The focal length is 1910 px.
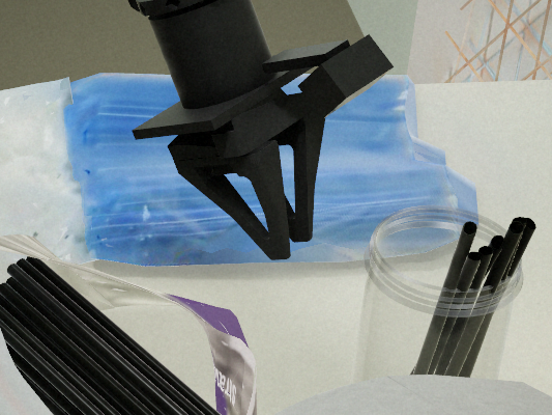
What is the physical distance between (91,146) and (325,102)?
585 millimetres

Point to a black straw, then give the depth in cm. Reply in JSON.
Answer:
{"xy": [124, 365], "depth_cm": 128.1}

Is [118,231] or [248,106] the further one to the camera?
[118,231]

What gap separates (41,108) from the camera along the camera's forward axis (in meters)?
1.639

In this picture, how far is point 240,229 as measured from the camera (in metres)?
1.484

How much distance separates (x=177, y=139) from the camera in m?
1.082

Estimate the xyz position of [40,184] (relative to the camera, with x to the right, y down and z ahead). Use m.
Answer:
(-0.190, -0.019, 1.547)

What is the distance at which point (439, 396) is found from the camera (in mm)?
681

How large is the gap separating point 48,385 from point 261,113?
33.1cm

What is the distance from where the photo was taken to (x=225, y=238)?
1.477 m

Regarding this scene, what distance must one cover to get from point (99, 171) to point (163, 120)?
0.484 meters

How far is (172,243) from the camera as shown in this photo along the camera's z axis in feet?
4.820

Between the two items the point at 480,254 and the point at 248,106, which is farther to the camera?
the point at 480,254

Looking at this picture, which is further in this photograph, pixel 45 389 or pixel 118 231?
pixel 118 231

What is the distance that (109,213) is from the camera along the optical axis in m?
1.489

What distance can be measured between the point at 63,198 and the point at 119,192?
0.046 meters

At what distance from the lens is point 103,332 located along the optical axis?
1.309 meters

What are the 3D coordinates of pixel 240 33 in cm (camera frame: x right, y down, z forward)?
(-1.9, -9.5, 104.6)
